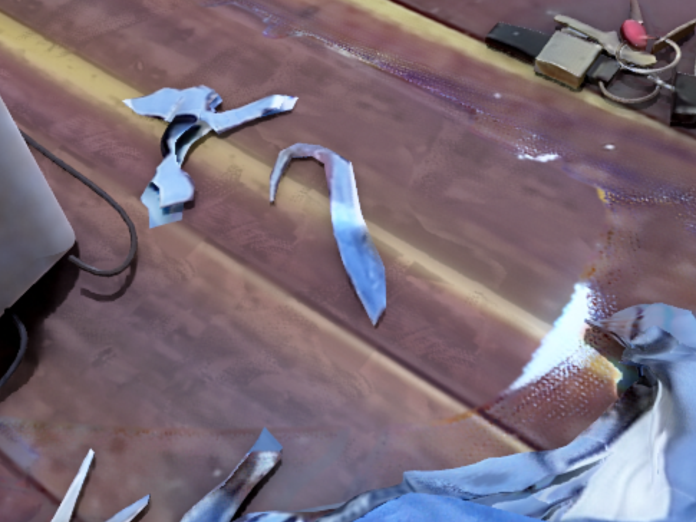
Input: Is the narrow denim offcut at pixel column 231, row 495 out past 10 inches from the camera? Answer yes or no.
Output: yes
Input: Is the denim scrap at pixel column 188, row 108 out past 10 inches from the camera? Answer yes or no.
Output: yes
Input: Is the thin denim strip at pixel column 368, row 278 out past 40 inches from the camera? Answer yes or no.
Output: no
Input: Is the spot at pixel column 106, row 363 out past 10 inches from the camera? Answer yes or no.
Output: yes
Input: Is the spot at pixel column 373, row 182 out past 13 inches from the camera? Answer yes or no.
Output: yes
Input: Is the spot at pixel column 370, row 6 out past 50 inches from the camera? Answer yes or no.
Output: no
